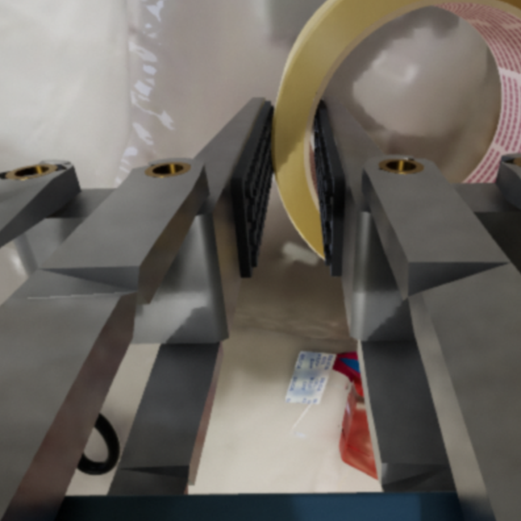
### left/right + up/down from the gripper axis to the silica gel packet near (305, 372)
The sideways and vertical offset from the gripper's axis to the silica gel packet near (305, 372) is 1 cm right and 18 cm down.

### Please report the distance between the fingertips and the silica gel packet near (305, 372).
The silica gel packet near (305, 372) sits 19 cm from the gripper's fingertips.

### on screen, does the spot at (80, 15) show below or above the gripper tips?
In the picture, the spot at (80, 15) is above the gripper tips.

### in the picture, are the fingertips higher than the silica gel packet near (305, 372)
Yes.

